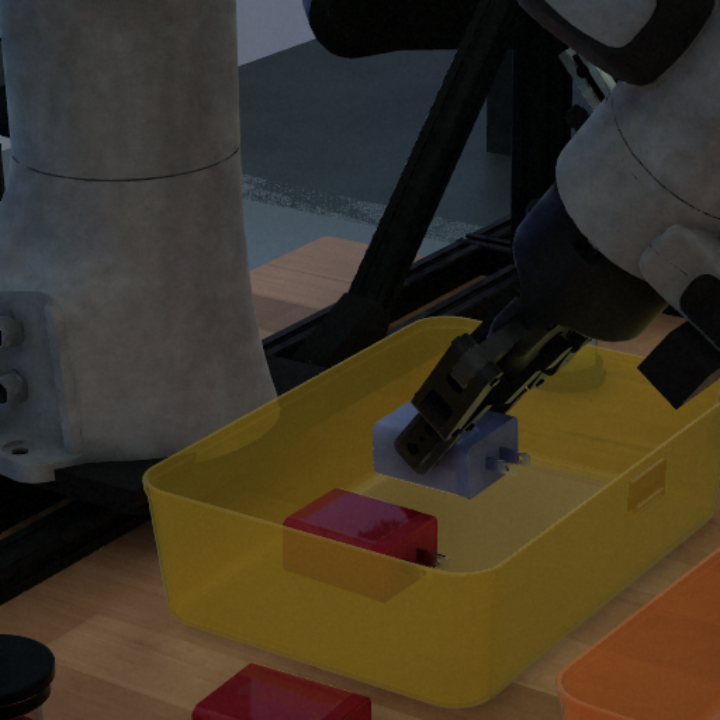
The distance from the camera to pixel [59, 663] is 102 centimeters.
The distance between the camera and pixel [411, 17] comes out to 152 centimeters.
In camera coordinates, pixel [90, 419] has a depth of 111 centimeters.
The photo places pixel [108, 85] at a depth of 106 centimeters.
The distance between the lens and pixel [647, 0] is 94 centimeters.
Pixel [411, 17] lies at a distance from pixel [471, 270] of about 18 centimeters.
